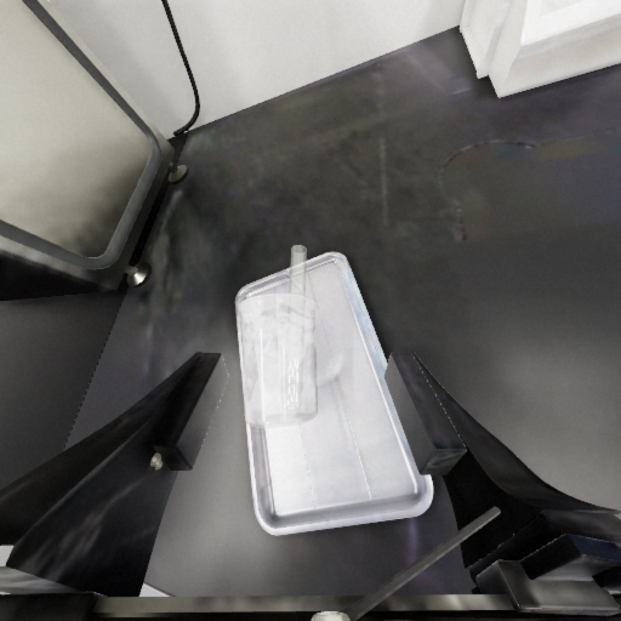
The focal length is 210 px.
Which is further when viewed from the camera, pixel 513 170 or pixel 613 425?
pixel 513 170

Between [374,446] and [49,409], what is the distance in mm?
483

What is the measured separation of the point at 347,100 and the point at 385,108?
3.22 inches

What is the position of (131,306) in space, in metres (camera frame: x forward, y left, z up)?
(0.345, 0.300, 0.007)

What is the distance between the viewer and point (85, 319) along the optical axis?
0.371 metres

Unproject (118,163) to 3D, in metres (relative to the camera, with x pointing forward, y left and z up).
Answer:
(0.316, 0.295, 0.226)

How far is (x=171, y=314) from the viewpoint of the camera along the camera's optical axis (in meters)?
0.310

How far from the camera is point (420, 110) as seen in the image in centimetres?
30.1

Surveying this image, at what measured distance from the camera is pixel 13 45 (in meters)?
0.226

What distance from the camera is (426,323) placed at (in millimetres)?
202

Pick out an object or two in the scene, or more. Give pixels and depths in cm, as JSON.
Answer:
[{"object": "clear glass beaker", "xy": [266, 396], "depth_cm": 15.6}, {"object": "clear test tube", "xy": [297, 252], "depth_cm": 23.8}]

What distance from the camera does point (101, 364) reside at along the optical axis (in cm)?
31.9

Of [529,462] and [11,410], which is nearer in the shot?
[529,462]

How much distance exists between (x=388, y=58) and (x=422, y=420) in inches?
22.75

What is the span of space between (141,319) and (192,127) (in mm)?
496

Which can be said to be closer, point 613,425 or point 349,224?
point 613,425

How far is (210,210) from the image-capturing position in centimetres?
37.1

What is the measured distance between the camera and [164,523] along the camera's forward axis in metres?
0.211
